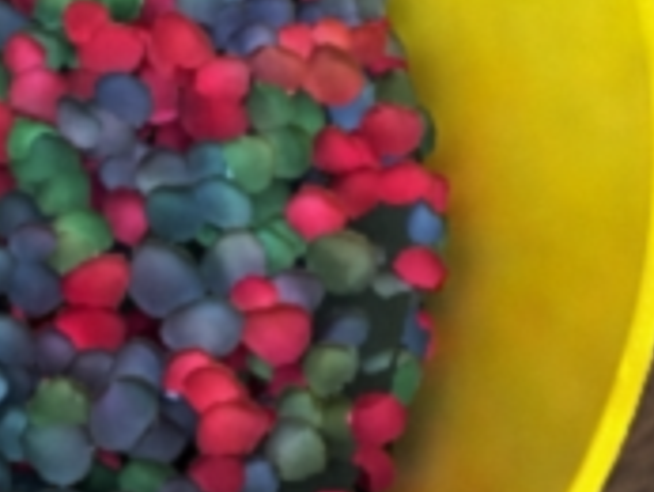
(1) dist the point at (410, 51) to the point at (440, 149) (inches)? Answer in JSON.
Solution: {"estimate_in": 0.5}
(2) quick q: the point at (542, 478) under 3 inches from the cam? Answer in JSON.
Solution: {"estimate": false}
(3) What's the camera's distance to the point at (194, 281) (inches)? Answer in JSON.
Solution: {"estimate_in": 7.9}
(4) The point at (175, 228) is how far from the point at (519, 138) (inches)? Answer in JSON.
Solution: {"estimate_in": 1.4}
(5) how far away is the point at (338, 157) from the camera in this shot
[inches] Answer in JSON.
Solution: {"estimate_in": 8.3}
